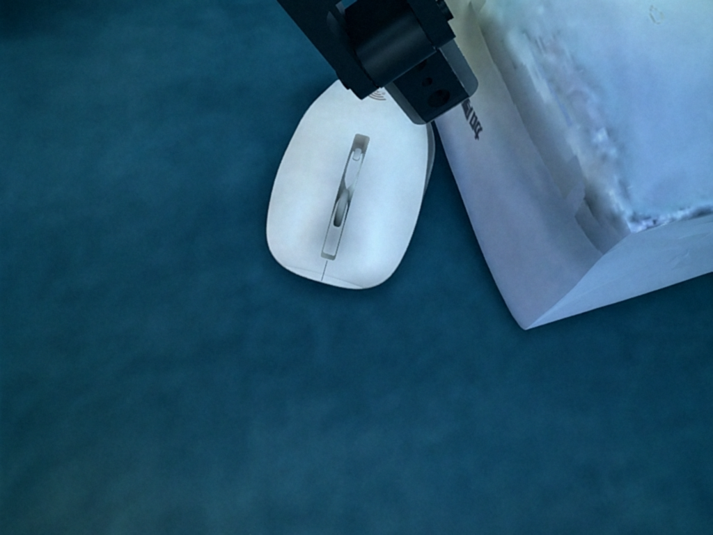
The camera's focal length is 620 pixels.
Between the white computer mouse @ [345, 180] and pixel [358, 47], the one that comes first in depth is pixel [358, 47].
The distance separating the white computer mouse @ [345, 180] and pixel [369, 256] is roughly 3.1 cm.
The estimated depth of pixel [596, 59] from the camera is 17.5 cm.
